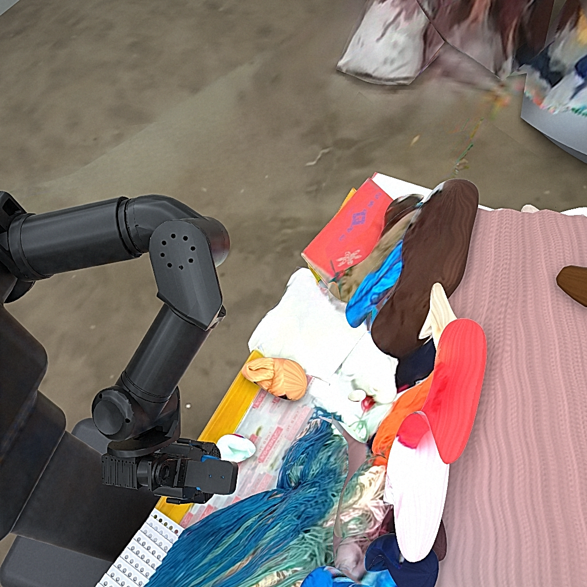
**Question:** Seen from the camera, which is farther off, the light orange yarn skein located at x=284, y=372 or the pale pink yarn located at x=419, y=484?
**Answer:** The light orange yarn skein.

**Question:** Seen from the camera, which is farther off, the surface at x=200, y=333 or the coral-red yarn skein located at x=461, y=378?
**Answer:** The coral-red yarn skein located at x=461, y=378.

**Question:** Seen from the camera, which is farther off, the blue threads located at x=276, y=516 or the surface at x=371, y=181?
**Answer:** The surface at x=371, y=181.

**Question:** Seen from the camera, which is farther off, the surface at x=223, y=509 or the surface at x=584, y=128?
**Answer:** The surface at x=584, y=128.

